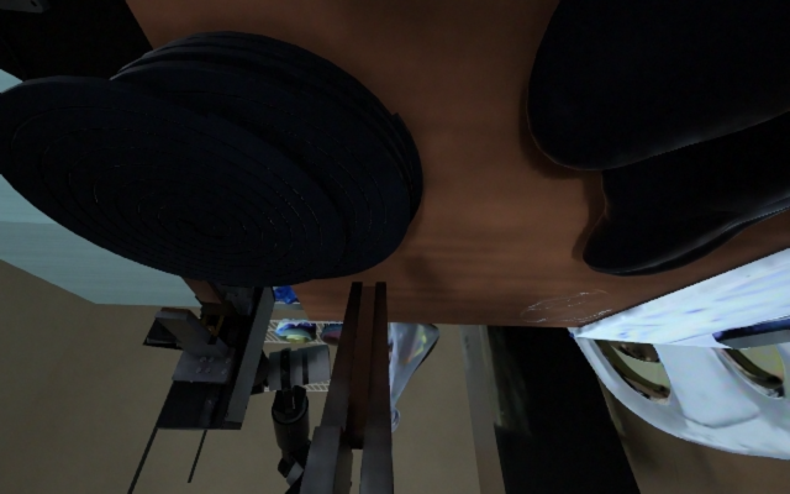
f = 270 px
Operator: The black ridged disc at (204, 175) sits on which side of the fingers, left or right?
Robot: Should be left.
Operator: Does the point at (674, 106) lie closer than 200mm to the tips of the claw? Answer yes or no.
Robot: Yes
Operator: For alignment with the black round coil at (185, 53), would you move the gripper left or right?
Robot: That's left.
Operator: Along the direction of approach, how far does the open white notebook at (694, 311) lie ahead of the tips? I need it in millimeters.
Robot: Around 77mm to go.
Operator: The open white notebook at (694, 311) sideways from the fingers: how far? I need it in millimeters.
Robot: Something like 271mm to the right.
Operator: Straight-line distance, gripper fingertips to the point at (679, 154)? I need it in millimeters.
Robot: roughly 117mm
